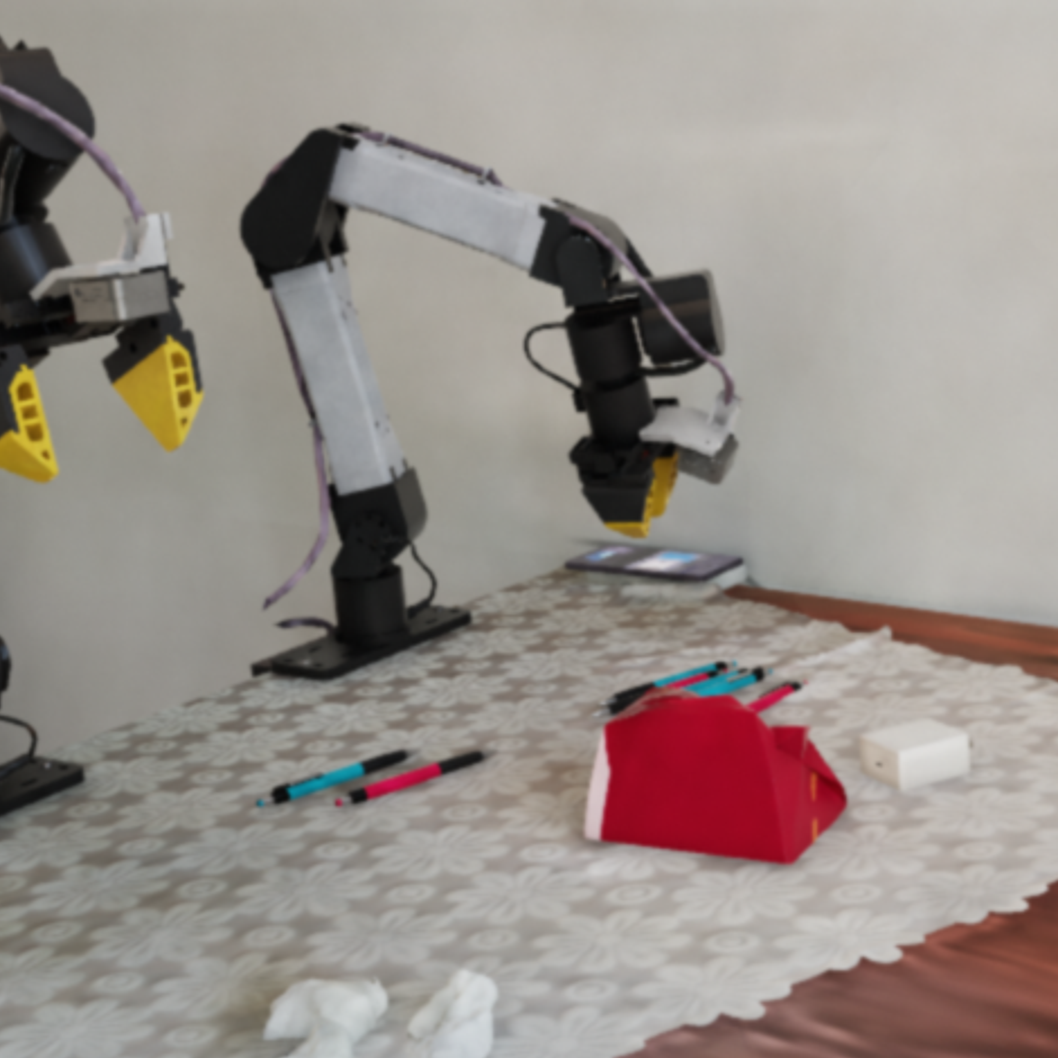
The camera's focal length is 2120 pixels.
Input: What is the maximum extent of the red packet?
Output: 0.16 m.
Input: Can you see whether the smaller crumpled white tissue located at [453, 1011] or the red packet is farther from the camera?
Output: The red packet.
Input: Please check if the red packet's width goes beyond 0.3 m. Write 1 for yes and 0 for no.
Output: 0
